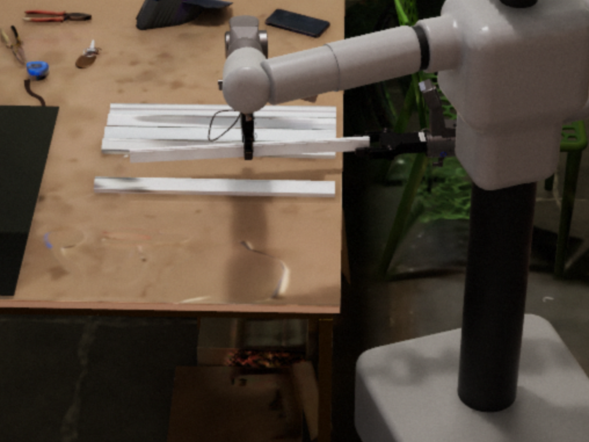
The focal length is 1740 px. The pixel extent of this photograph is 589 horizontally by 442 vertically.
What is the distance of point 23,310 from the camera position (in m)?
3.368

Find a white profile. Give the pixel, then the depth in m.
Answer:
[104,183], 3.590 m

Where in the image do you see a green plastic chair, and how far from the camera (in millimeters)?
(561,253), 4486 millimeters

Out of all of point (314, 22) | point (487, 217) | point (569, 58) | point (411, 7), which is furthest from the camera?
point (411, 7)

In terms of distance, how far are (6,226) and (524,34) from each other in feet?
3.619

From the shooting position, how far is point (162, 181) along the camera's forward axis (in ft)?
11.783

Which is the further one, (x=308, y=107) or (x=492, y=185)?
(x=308, y=107)

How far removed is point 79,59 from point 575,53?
4.187ft

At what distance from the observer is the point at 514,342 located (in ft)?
12.039

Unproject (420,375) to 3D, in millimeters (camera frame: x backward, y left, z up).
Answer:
(-3865, -279, -342)

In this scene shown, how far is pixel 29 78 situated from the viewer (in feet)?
12.887

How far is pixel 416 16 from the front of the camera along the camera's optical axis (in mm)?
4500

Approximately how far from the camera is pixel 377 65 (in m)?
3.165

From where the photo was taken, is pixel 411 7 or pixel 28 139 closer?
pixel 28 139

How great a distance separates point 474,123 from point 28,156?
0.999m

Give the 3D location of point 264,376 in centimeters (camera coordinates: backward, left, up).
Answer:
(-413.0, 7.0, -36.8)

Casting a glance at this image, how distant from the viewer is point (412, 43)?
318.4 centimetres

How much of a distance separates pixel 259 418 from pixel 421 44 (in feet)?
3.858

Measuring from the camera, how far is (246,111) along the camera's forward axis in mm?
3124
